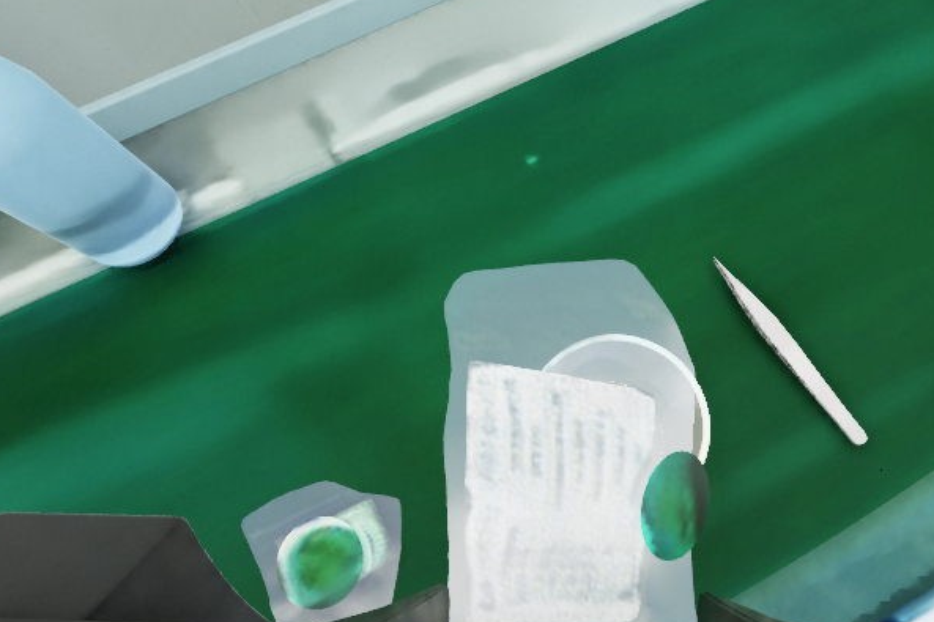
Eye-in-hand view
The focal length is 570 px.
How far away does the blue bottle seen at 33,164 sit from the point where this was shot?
about 8.8 inches
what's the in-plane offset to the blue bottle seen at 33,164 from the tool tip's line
left 8.3 inches and up 3.7 inches
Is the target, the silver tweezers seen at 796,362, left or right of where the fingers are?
right
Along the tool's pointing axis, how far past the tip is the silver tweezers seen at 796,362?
about 5.5 inches
